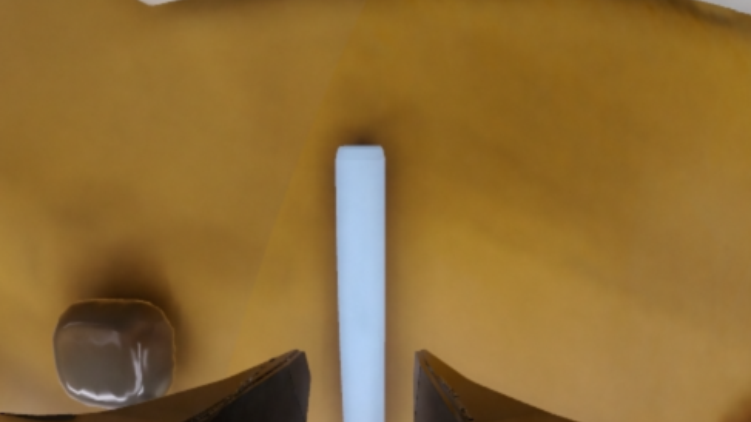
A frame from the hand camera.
The forward distance from the fingertips along the gripper's axis to the blue handle at (364,248) is 27 millimetres.
